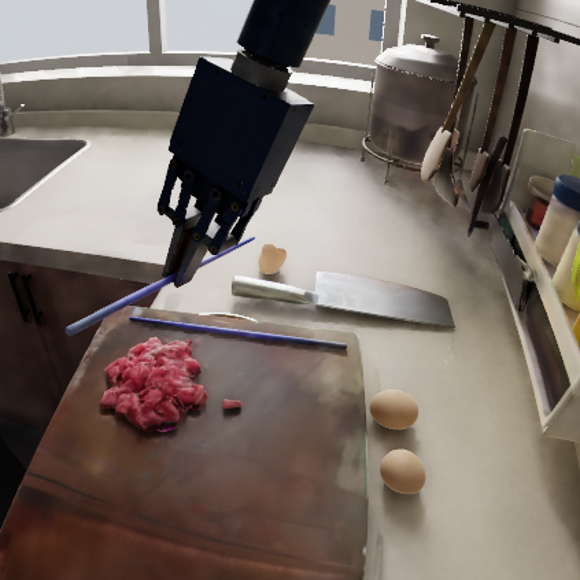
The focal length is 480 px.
The depth of the spot at pixel (279, 121) is three hundred five millimetres.
The distance from the camera to the spot at pixel (200, 76) is three hundred eighteen millimetres.
In the real scene, the spot at pixel (492, 111) and the utensil rack near (551, 33) are separated by one hundred sixty-two millimetres, point to point.
As for the utensil rack near (551, 33) and the spot at pixel (66, 71), the farther away is the spot at pixel (66, 71).
The spot at pixel (492, 111) lies at roughly six hundred fifty-nine millimetres from the camera.
The depth of the spot at pixel (13, 69) is one thousand two hundred eighty-one millimetres.
Between the spot at pixel (67, 292) and the spot at pixel (244, 63), the one that lies farther from the camera is the spot at pixel (67, 292).
